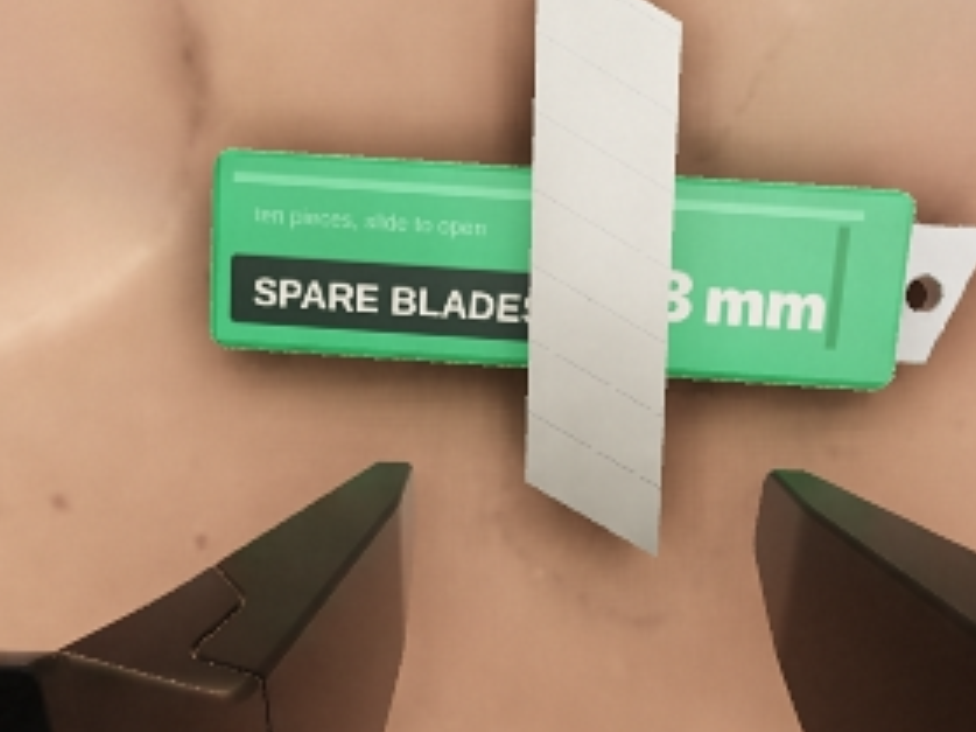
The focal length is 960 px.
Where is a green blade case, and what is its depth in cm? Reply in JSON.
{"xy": [407, 288], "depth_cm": 12.8}
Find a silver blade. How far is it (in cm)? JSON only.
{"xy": [575, 159], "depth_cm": 12.3}
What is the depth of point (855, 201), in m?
0.124
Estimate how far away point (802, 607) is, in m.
0.094
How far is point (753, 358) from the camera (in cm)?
12.8
